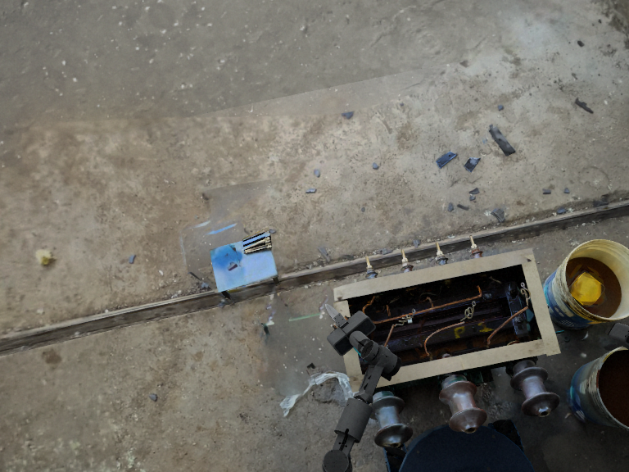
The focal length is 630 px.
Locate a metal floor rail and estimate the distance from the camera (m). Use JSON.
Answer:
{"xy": [214, 301], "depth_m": 2.750}

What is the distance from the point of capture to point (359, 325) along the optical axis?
1857mm

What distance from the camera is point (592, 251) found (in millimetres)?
2492

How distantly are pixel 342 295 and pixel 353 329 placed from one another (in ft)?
0.688

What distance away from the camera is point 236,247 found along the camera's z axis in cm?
262.0

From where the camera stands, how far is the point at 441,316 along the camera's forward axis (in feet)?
7.028

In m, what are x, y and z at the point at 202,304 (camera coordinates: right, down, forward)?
(-0.488, 0.299, 2.748)

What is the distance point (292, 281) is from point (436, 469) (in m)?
0.974

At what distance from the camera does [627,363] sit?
2.328 m

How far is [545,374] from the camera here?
2029mm

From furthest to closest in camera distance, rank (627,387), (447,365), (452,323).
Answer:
1. (627,387)
2. (452,323)
3. (447,365)

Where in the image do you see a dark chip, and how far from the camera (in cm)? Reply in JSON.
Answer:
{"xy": [504, 149], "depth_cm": 289.2}

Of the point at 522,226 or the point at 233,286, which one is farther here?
the point at 522,226

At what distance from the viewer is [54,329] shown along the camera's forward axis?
2740mm

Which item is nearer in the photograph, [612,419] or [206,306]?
[612,419]

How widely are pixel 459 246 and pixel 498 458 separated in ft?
2.992

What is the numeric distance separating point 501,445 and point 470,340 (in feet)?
1.459

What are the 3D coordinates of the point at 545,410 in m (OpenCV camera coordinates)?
(0.713, 0.536, 1.939)

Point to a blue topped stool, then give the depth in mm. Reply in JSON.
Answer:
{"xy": [241, 270], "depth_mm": 2591}

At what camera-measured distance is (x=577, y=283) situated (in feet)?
8.121
